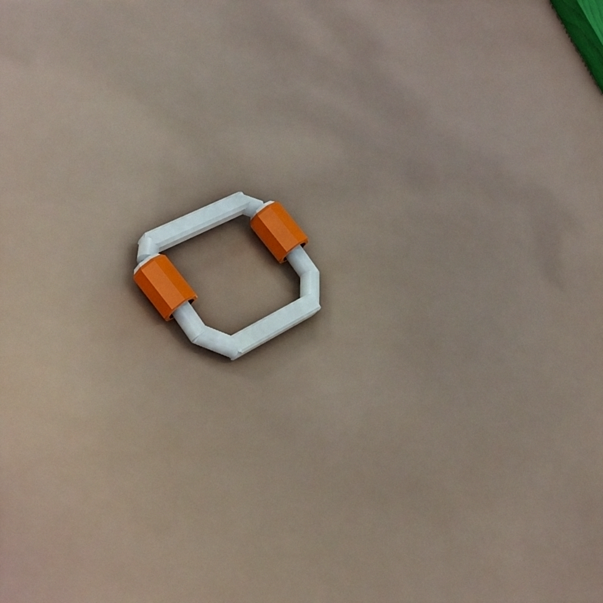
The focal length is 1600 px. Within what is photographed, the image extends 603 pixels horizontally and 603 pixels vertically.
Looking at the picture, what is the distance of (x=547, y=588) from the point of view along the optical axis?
409mm

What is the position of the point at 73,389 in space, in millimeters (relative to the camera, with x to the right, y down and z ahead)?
(-52, 20, 362)

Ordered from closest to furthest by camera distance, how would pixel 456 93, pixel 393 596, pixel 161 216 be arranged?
pixel 393 596, pixel 161 216, pixel 456 93

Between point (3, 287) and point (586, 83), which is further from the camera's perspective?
point (586, 83)

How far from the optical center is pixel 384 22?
51.7 cm

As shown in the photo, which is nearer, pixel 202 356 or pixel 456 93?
pixel 202 356

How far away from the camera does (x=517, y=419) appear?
440 millimetres

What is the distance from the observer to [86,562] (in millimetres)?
338

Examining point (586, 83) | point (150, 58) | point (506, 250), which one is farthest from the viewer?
point (586, 83)

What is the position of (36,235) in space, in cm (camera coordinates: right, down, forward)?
(-6.4, -1.6, 38.3)

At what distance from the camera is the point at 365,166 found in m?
0.468

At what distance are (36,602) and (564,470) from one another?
170 millimetres

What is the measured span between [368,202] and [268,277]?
5.4 cm

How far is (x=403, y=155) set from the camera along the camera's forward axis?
48.1 cm

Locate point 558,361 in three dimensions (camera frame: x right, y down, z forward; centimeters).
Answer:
(7.5, 1.7, 46.5)

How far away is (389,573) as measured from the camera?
0.382 metres

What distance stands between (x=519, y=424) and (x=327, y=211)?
0.079 metres

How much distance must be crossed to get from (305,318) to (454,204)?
90mm

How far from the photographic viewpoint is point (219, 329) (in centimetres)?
39.8

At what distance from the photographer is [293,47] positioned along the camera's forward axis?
0.482m

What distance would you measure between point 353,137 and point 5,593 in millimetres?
199

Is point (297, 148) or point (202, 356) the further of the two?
point (297, 148)

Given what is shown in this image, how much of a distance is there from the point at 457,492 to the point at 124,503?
0.324 feet
